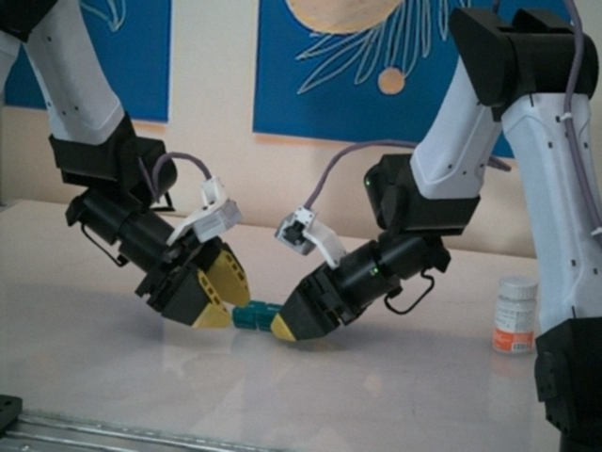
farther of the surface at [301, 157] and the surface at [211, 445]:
The surface at [301, 157]
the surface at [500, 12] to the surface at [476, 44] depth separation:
0.63 metres
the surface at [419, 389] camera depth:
1.41 metres
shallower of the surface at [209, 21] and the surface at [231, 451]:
The surface at [231, 451]
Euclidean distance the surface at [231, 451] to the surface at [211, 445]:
0.02 metres
